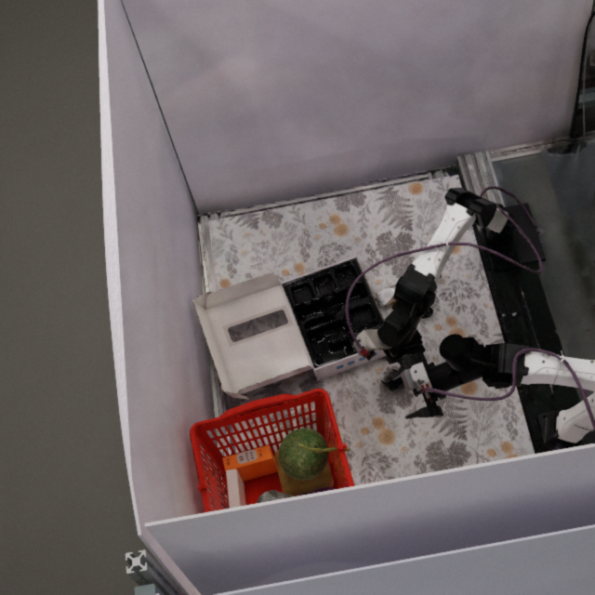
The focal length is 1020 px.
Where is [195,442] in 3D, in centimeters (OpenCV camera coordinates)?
(-22.5, 32.0, 226.7)

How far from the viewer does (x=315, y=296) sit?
8.629 feet

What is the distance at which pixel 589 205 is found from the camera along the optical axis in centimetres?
273.6

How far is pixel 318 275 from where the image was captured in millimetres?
2659

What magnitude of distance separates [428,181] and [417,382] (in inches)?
36.81

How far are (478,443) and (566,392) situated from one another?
0.253m

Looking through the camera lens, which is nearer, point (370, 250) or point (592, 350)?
point (592, 350)

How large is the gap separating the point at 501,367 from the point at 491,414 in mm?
470

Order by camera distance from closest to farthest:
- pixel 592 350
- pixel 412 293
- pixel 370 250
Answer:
pixel 412 293, pixel 592 350, pixel 370 250

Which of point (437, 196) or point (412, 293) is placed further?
point (437, 196)

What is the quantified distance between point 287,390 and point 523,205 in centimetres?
79.5

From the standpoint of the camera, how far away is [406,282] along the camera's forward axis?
2.263 meters

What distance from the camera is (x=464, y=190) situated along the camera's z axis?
7.699ft

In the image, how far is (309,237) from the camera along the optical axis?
2.785 m

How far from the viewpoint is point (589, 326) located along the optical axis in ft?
8.406

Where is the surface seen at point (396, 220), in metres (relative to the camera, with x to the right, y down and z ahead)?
(0.268, -0.208, 2.778)

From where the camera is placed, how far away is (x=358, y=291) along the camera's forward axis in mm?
2655

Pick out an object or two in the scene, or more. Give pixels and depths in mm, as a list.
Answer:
- orange small box [254,463]: 2376 mm
- black moulded tray [328,319]: 2613 mm
- white box [245,337]: 2583 mm
- red plastic basket [340,459]: 2221 mm
